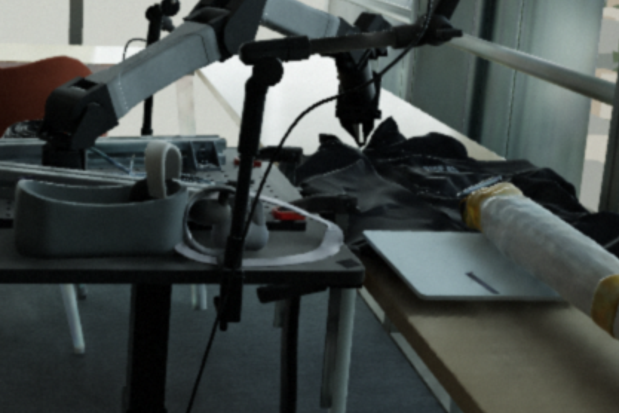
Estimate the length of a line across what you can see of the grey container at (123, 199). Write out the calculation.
Actual size ≈ 18.8 cm
Edges: (14, 196), (186, 202)
Size in pixels = sqrt((186 - 14)^2 + (202 - 196)^2) = 172 px
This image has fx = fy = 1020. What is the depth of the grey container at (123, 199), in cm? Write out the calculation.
Depth = focal length * actual size / size in pixels = 1020 * 18.8 / 172 = 111.5 cm
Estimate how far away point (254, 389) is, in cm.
247.9
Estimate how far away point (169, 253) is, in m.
1.144
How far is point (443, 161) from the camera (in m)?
1.750
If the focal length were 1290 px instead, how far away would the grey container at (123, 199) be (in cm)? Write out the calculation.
Depth = focal length * actual size / size in pixels = 1290 * 18.8 / 172 = 141.0 cm
